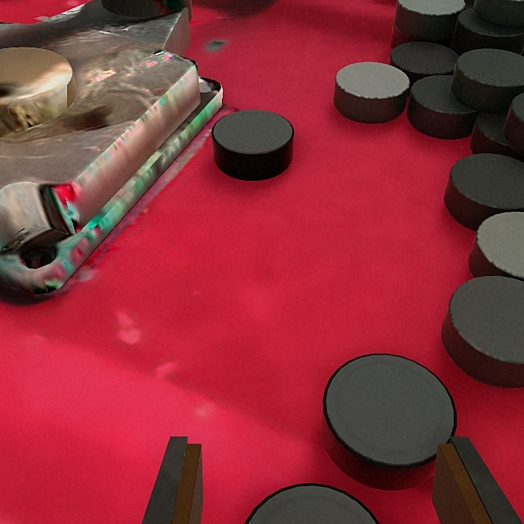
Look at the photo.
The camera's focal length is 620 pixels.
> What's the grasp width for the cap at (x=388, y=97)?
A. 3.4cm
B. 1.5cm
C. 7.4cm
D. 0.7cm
A
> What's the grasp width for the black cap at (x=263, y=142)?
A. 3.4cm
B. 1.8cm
A
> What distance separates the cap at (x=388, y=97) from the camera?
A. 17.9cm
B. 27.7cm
B
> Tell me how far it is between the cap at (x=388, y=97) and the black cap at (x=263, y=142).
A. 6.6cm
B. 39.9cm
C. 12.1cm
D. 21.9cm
A
